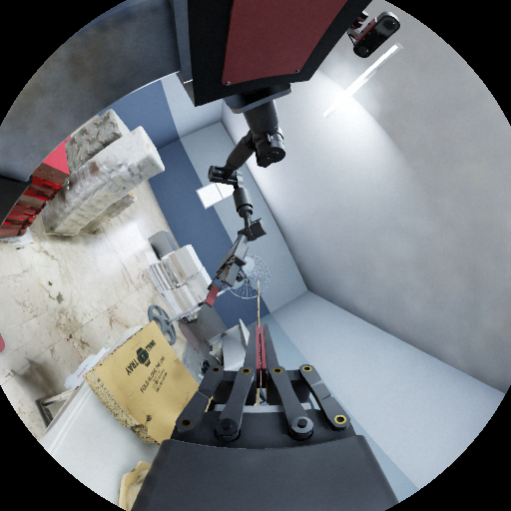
the brown cardboard blank @ (155, 386) lateral offset from the fingertips (cm) = 18.4 left
vertical error from the tool axis to the brown cardboard blank @ (155, 386), wrist view (cm) = 16.3 down
the brown cardboard blank @ (155, 386) along-axis distance ahead of gripper (cm) = 5.7
